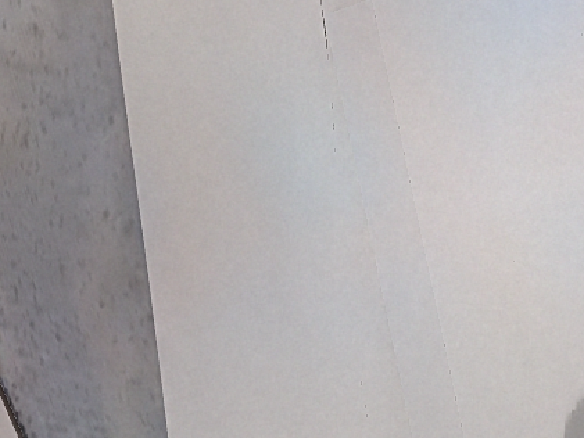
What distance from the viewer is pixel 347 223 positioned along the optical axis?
318mm

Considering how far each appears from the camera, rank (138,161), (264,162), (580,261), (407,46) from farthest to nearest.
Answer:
(138,161) > (264,162) > (407,46) > (580,261)

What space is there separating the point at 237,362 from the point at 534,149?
0.389ft

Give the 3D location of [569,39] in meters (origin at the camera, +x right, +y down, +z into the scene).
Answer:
(0.073, -0.047, 0.280)

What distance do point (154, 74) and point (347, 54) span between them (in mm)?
73

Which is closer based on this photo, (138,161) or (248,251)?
(248,251)

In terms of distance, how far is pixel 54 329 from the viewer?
387 mm

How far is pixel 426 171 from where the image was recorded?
302mm

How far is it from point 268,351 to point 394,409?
0.046m

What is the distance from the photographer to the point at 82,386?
1.252 feet

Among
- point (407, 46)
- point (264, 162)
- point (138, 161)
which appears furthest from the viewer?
point (138, 161)

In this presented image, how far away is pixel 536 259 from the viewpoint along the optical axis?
286 millimetres

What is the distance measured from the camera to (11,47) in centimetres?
39.0

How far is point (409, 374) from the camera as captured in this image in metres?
0.307

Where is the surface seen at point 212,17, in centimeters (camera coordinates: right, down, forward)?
(-2.5, -6.4, 34.0)

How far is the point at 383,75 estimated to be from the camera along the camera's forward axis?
308mm

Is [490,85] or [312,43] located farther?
[312,43]

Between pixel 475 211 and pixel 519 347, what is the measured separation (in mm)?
39

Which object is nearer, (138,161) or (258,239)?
(258,239)

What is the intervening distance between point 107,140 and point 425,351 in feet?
0.454

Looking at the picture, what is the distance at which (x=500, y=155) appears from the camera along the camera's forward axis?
291mm

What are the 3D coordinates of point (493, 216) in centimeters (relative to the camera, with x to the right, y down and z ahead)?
(5.5, -0.1, 29.2)
